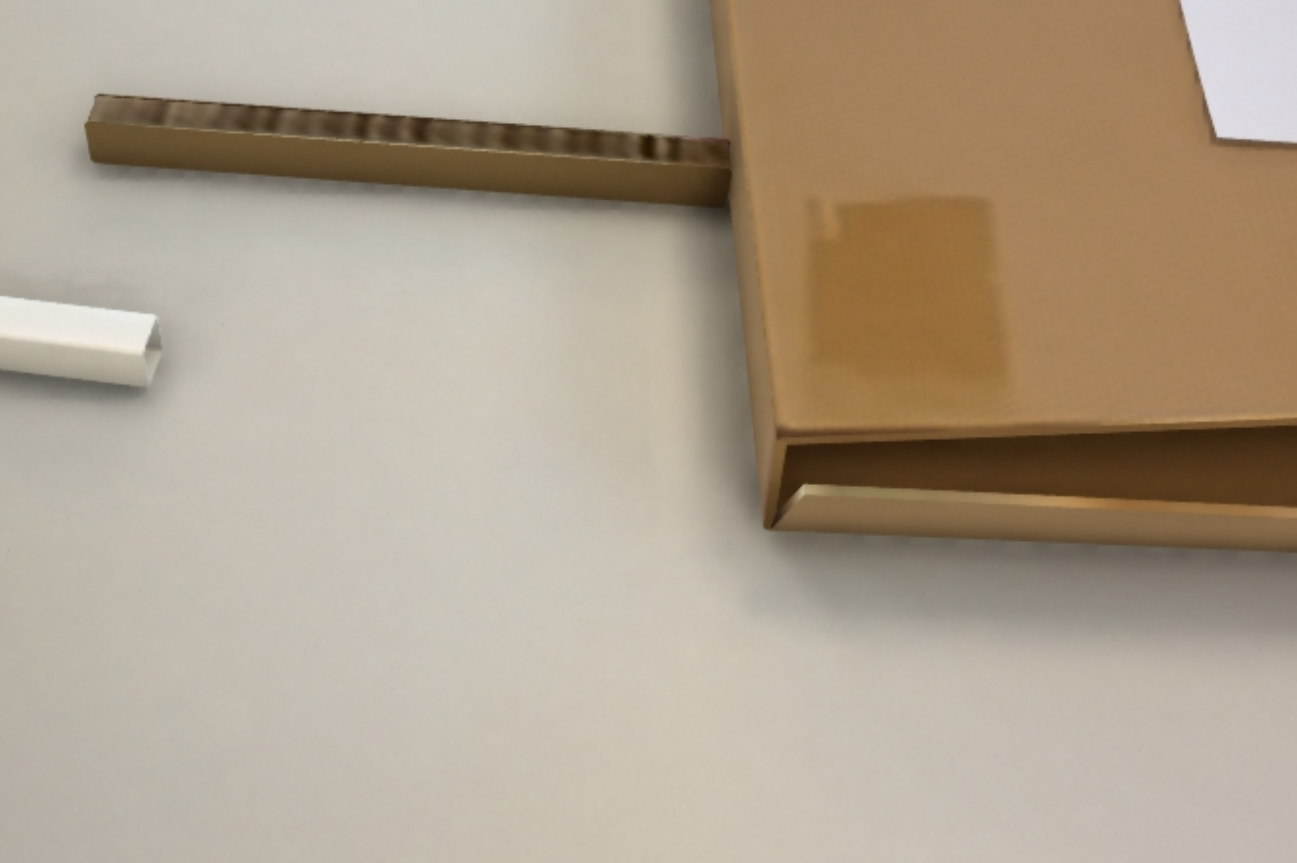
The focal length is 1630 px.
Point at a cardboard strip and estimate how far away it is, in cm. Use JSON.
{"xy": [703, 185], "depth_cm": 51.8}
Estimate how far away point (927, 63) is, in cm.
50.9
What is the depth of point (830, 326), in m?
0.43
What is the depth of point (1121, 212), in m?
0.46
